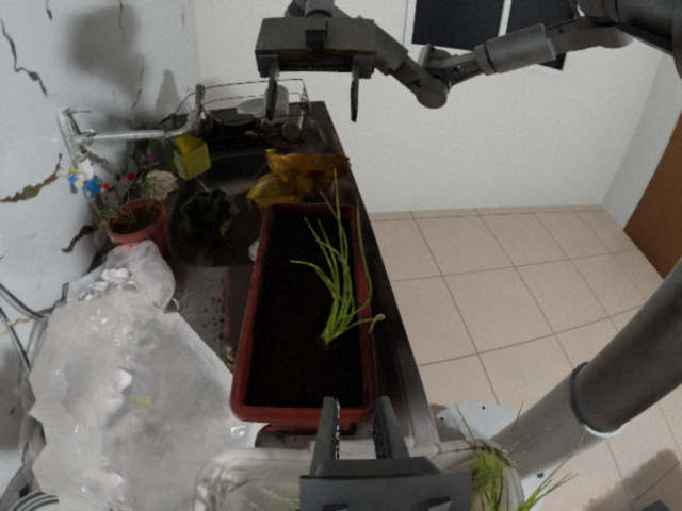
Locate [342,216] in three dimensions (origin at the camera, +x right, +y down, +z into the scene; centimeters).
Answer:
(0.2, -6.0, 53.3)

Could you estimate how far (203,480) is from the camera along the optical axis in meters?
0.221

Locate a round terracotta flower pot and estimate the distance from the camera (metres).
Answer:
[124, 225], 0.537 metres

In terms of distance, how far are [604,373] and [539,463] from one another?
0.300 m

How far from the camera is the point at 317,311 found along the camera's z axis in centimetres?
40.1

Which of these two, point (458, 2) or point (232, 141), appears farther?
point (458, 2)

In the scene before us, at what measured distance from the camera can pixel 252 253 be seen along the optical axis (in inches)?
31.28

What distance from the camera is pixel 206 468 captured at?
0.228 m

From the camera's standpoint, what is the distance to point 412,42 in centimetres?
149.1

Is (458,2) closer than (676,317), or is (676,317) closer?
(676,317)

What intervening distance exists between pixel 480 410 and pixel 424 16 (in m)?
1.755

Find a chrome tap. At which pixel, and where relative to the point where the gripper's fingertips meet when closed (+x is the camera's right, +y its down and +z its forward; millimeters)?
(200, 120), offset (-258, -319, 401)

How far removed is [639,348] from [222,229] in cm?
89.8

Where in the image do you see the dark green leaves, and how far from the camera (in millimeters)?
(213, 219), 736 millimeters

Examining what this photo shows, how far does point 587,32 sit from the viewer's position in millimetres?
400

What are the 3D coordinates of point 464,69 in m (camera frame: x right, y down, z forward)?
(0.253, -0.382, 0.611)

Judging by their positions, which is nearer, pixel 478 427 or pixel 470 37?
pixel 478 427

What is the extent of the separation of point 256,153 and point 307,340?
656 millimetres

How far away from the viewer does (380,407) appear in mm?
143

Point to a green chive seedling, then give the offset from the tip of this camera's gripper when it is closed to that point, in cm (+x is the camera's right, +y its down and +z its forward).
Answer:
(322, 340), offset (-2.7, 1.4, 21.5)

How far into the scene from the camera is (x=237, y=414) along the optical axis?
0.290 m
